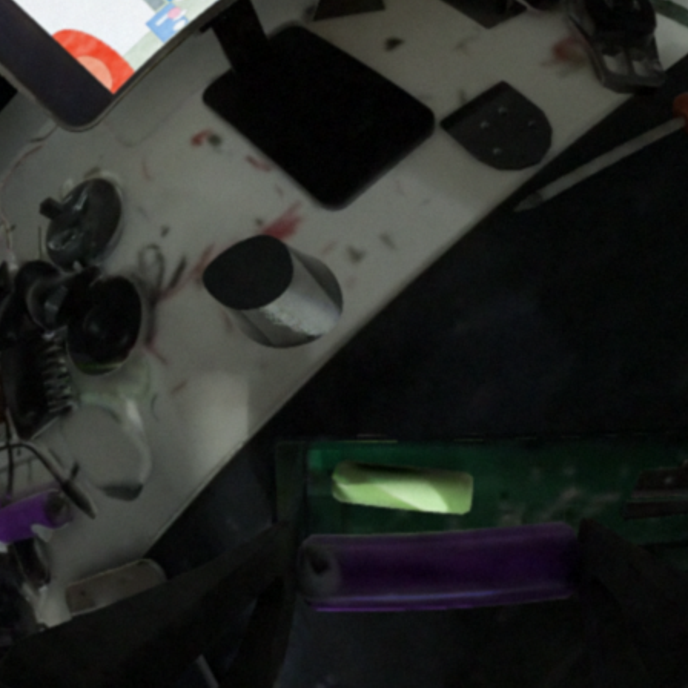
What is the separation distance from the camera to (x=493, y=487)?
0.151 metres

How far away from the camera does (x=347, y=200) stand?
0.621 ft

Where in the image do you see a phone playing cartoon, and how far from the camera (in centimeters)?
[95, 31], 11.4 centimeters

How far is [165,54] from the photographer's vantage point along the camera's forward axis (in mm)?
131

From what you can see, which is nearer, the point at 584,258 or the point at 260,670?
the point at 260,670

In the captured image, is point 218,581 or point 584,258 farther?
point 584,258

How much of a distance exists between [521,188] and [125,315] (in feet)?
0.597

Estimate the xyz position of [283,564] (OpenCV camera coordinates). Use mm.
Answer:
(-16, 51, 100)

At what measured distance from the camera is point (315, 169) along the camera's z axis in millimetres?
190

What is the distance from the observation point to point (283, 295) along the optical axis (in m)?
0.152

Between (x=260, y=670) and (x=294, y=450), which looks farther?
(x=294, y=450)

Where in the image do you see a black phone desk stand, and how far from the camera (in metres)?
(324, 111), 0.196 metres

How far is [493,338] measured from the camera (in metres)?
0.169

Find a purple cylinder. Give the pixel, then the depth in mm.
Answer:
(416,579), 98 mm

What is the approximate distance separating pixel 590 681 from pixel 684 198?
0.217m

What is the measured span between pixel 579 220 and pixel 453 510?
0.417 ft

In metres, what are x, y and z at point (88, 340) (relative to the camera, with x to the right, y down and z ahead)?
(-0.123, -0.005, 0.201)

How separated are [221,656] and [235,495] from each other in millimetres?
76

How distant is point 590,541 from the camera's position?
0.284 ft

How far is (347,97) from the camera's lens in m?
0.195
